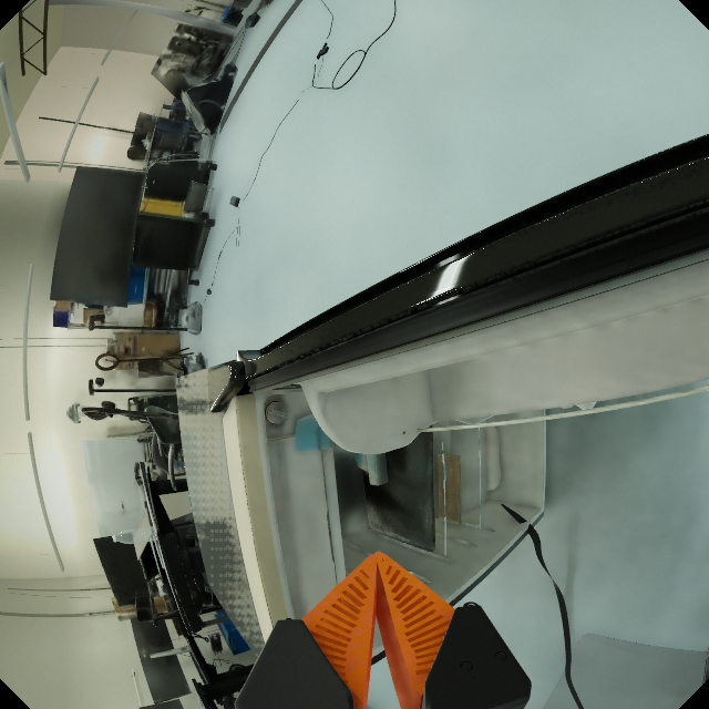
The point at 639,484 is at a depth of 575 mm.
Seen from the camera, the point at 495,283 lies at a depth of 103 mm.
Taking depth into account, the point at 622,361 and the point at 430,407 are 196 mm apart.
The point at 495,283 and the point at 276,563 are 326 mm apart.
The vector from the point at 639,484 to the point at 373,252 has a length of 1272 mm.
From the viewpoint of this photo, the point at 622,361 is 190 mm away.
